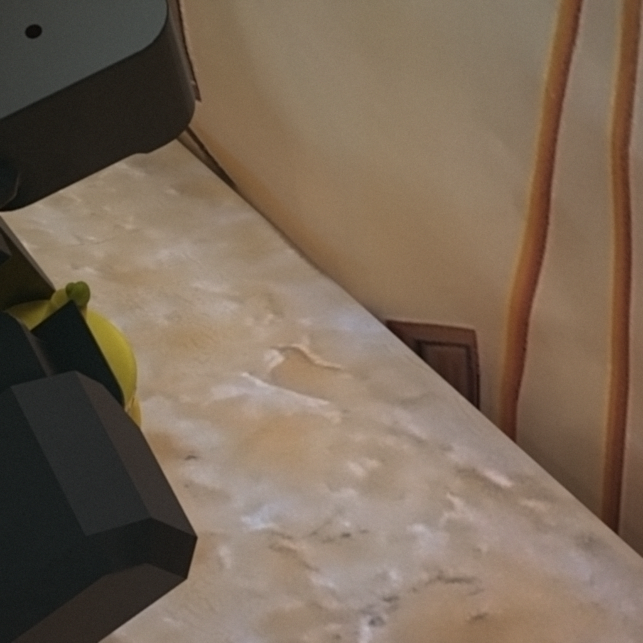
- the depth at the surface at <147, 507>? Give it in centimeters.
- about 39.5 cm
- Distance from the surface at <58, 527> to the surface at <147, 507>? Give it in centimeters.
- about 1.6 cm
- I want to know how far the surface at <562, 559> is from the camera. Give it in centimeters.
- about 88.4 cm
